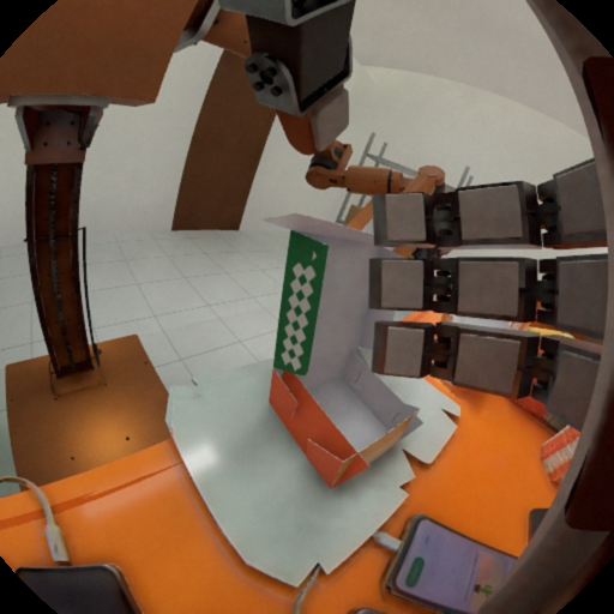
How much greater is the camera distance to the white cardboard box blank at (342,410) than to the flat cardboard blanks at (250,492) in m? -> About 0.098 metres.
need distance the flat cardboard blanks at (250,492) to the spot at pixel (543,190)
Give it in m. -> About 0.252 metres.
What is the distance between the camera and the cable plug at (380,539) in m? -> About 0.148 metres.
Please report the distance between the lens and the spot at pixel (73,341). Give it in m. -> About 0.611 metres.
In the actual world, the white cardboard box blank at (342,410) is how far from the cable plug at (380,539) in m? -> About 0.132 metres.
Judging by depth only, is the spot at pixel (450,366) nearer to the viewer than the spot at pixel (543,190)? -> No.
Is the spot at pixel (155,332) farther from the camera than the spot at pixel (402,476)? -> Yes.
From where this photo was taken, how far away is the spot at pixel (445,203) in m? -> About 0.129 metres.
